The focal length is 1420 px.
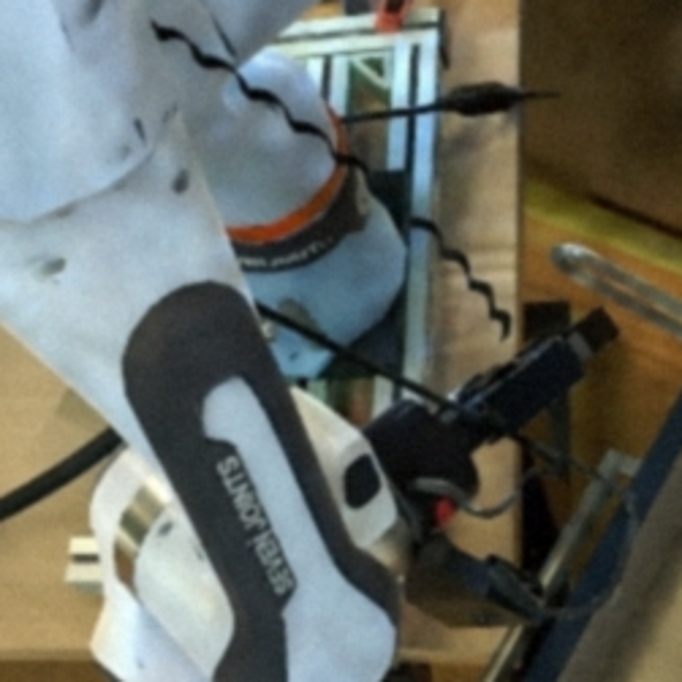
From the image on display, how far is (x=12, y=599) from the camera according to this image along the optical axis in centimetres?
112.5

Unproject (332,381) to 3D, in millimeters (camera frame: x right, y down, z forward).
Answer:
(-6, 33, 1131)

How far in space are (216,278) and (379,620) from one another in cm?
19.7

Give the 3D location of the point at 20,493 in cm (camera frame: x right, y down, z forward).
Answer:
(-24.8, 11.8, 109.6)

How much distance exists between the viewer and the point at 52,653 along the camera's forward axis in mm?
1111

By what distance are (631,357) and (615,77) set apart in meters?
0.455

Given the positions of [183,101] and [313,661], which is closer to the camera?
[313,661]

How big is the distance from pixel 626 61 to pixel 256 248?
69.6 centimetres

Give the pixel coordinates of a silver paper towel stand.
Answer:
(656,294)

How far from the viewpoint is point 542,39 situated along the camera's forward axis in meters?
1.581

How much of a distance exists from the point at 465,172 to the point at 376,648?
61.8cm

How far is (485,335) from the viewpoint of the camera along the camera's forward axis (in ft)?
3.690

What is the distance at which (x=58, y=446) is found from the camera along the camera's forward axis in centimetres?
117.4

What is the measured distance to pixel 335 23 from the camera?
124.6 cm

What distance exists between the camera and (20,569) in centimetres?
113.4

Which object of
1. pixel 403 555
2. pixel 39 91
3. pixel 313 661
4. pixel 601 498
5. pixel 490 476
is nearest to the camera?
pixel 39 91

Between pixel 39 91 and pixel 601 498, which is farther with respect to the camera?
pixel 601 498

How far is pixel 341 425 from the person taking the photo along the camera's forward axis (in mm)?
752
